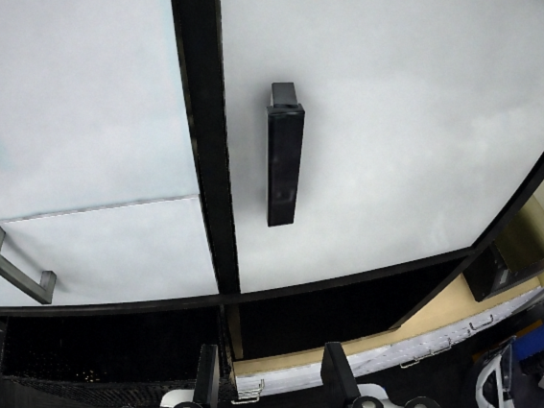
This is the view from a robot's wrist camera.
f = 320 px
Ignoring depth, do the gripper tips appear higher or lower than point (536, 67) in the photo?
lower
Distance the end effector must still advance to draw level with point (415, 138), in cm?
8.2 centimetres
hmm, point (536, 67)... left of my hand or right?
right
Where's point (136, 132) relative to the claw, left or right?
left
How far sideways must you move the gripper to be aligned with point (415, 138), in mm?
right: 106 millimetres
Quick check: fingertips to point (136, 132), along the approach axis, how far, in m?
0.051 metres
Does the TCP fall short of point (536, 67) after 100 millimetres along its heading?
no
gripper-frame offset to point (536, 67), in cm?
right: 20.4 centimetres / up: 16.8 centimetres / forward: 5.0 centimetres
